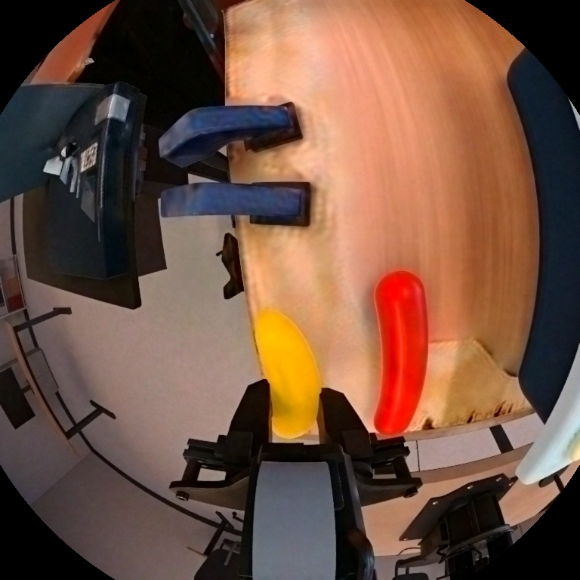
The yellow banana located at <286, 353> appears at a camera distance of one hundred eight millimetres.
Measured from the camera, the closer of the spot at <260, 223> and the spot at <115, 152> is the spot at <260, 223>.
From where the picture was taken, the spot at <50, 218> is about two hundred ninety-one millimetres away.
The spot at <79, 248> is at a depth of two hundred sixty-eight millimetres.
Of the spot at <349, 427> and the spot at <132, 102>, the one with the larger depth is the spot at <132, 102>.
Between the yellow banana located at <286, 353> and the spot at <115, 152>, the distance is three hundred fifty-five millimetres.
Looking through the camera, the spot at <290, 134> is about one hundred eight millimetres away.
